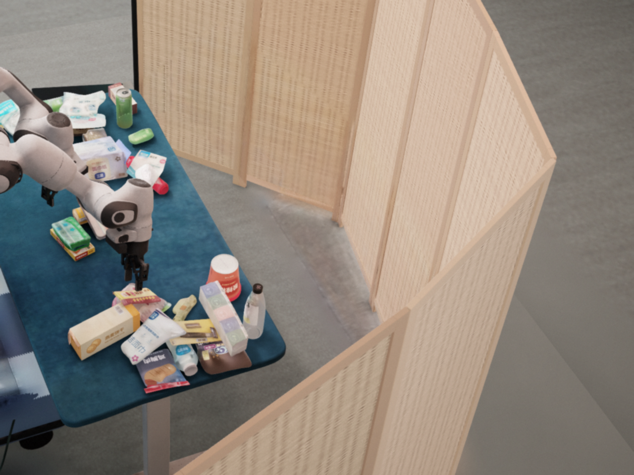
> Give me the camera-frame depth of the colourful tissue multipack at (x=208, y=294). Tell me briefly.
It's about 11.4 feet away.
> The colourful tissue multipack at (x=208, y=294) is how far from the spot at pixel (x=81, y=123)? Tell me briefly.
Looks like 3.1 feet.
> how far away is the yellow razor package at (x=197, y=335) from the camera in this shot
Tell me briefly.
I'd estimate 11.2 feet.
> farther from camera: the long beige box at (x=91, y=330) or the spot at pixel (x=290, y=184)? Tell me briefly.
The more distant is the spot at pixel (x=290, y=184).
